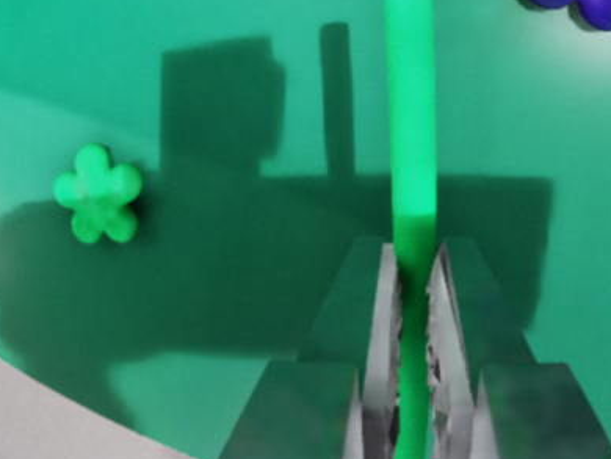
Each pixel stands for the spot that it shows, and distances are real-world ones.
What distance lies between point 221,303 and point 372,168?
0.06m

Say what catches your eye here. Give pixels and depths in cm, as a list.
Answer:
- green flower (83, 188): 12.3 cm

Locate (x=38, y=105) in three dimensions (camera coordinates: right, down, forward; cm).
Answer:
(-8.3, -4.0, 12.4)

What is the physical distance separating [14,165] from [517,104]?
0.494 feet

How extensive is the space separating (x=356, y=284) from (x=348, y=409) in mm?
28

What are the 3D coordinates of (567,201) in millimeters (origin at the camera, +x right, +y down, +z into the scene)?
(64, -9, 100)

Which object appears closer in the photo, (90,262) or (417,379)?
(417,379)

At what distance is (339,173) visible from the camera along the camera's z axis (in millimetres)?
112

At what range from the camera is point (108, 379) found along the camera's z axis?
165 millimetres

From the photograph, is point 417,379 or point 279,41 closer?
point 417,379

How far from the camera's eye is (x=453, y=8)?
9.1 centimetres

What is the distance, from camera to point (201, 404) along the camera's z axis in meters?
0.16

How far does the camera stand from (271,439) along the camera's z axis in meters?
0.03

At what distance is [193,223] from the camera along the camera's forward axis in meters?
0.13

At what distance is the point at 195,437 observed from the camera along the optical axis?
0.548 feet

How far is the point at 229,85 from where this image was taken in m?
0.11

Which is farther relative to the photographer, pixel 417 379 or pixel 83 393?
pixel 83 393
